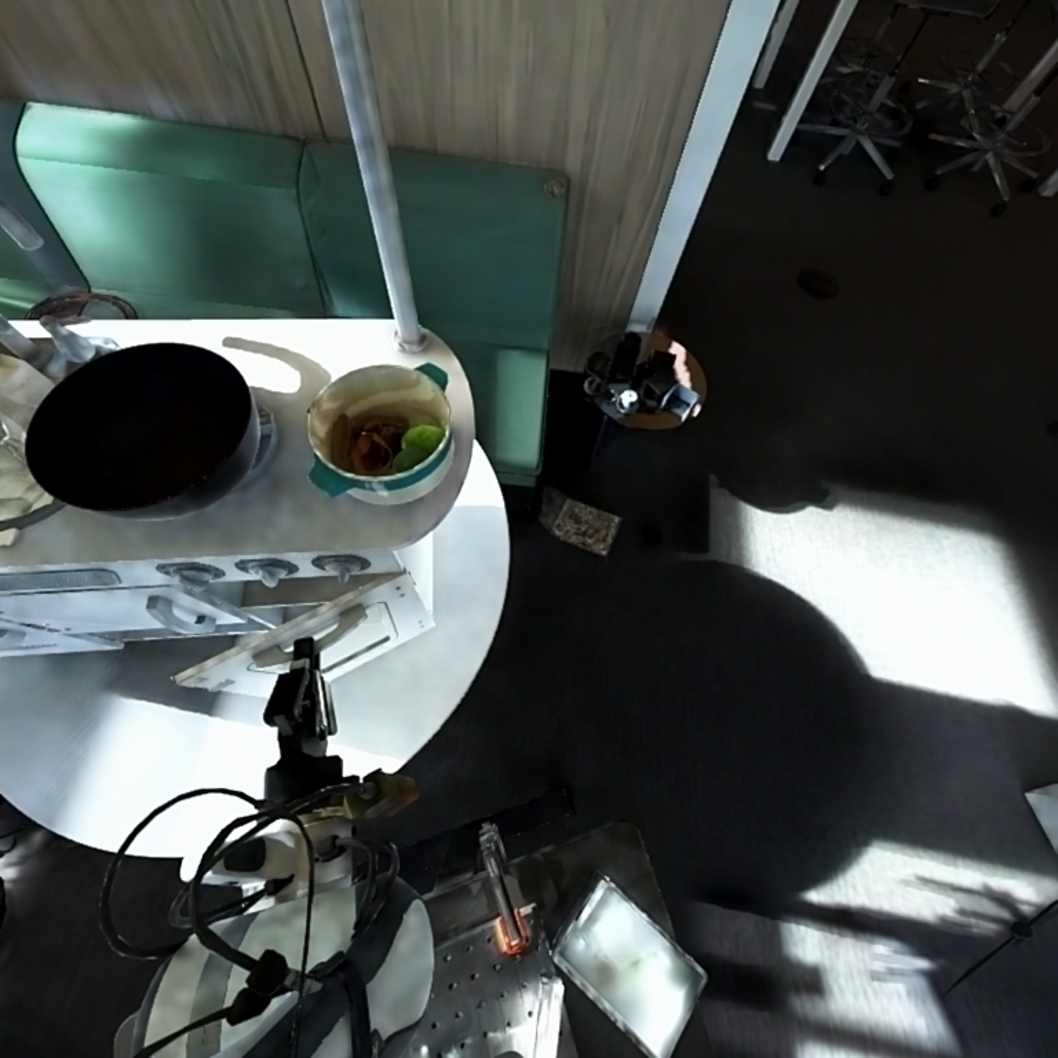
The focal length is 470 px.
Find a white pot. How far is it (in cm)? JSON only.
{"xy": [389, 382], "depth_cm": 45.2}
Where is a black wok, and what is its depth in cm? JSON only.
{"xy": [134, 441], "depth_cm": 44.4}
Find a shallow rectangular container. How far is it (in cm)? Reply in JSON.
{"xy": [667, 989], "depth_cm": 53.5}
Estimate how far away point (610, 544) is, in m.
1.759
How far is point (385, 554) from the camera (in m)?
0.482
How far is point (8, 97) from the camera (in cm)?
132.1
